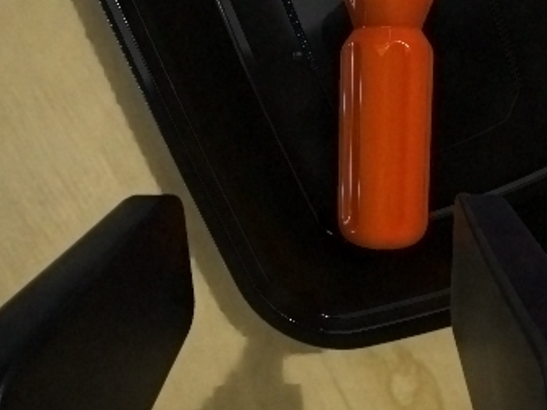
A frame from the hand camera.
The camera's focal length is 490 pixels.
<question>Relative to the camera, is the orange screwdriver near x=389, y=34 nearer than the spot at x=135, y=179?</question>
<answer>Yes</answer>
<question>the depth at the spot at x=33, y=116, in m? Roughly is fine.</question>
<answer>Around 0.21 metres</answer>
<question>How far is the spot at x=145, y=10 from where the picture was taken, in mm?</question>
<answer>Around 145 millimetres</answer>
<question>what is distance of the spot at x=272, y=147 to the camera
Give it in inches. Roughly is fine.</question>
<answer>Around 7 inches</answer>
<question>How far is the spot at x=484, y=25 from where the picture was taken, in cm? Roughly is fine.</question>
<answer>Around 15 centimetres</answer>
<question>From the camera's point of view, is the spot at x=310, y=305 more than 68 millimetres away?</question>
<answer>Yes</answer>
